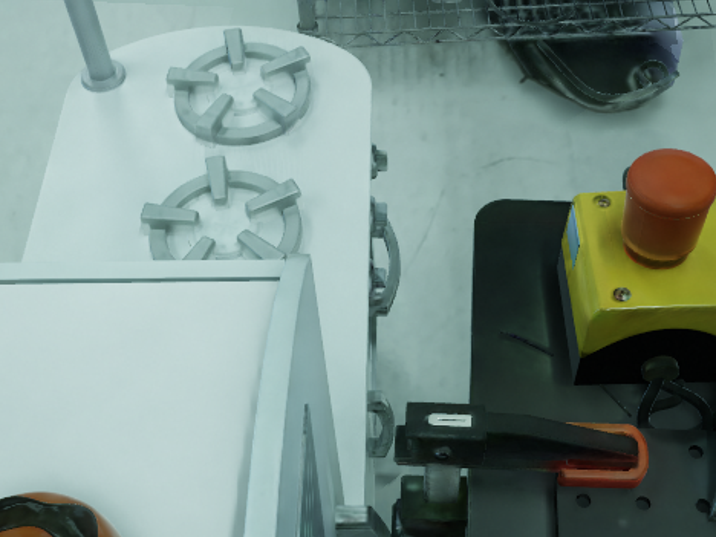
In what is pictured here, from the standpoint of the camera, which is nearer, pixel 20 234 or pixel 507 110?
pixel 20 234

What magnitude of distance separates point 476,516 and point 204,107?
2.048ft

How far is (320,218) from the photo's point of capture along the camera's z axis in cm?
90.0

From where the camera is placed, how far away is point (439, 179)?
1.51 meters

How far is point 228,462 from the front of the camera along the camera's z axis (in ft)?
1.17

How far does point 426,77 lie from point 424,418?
49.63 inches

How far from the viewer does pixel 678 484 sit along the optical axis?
0.45 metres

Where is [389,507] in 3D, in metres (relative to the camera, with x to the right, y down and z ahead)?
(0.037, 0.281, 1.211)

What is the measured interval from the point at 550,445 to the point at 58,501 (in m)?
0.21

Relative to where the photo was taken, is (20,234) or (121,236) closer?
(121,236)

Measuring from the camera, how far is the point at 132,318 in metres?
0.39

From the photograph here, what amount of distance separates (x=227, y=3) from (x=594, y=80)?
655 millimetres

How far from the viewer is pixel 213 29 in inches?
41.43

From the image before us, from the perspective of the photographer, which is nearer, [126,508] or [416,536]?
[126,508]

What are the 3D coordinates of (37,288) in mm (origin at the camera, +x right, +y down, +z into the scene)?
(-125, 8, 404)

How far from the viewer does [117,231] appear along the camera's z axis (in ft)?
2.96

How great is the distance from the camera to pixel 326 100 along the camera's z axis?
0.99m
